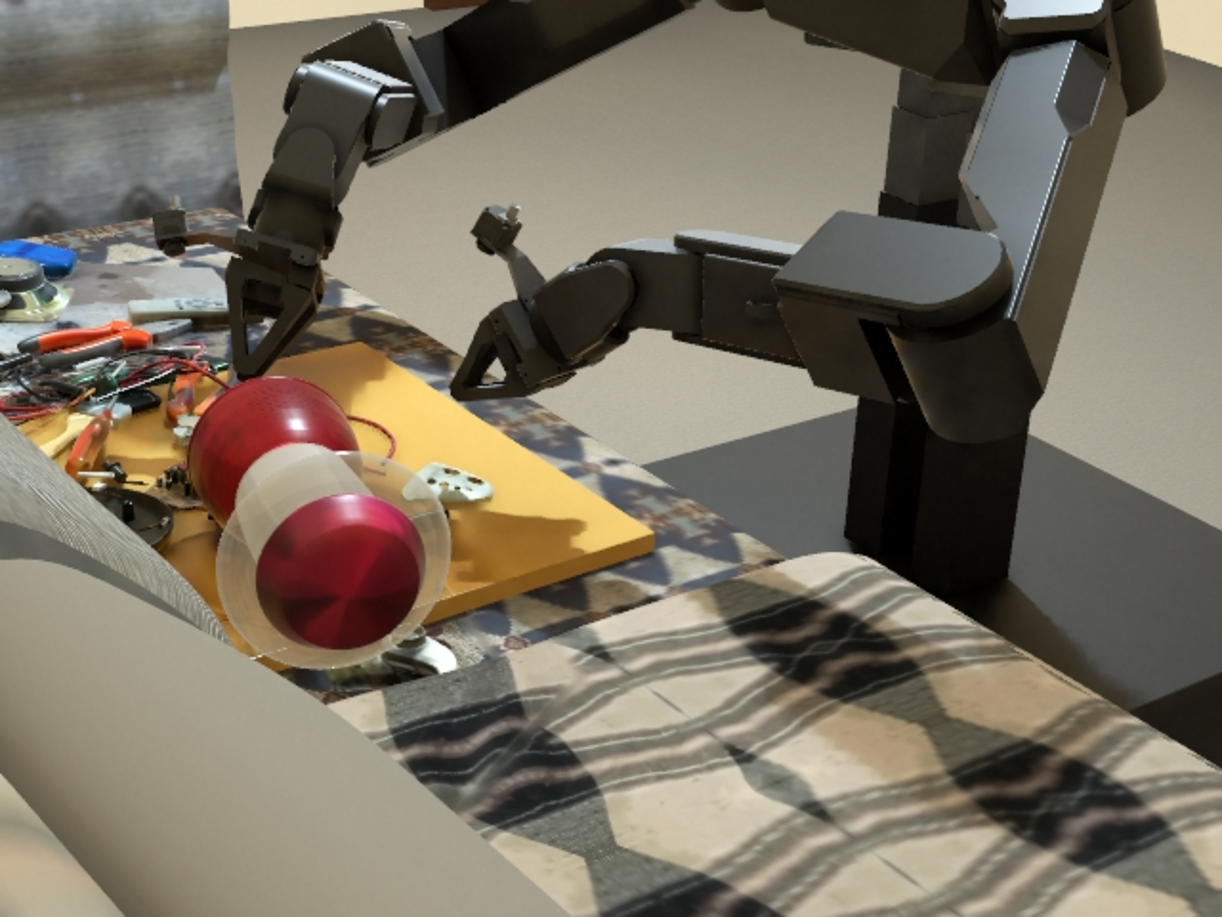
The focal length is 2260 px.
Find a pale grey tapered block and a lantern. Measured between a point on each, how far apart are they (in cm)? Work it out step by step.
Pale grey tapered block: pixel (140, 312), depth ~ 206.9 cm
Lantern: pixel (327, 577), depth ~ 148.2 cm
Gap across the image ~ 34.8 cm
Depth gap = 206.9 - 148.2 = 58.7 cm
Straight-line distance = sqrt(gap across the image**2 + depth gap**2) = sqrt(34.8**2 + 58.7**2) = 68.2 cm
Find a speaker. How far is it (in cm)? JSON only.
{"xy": [48, 304], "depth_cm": 209.3}
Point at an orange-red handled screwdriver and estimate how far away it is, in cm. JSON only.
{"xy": [90, 438], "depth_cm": 177.9}
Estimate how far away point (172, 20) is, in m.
2.302
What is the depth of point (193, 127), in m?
2.356
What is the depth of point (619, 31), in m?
2.002
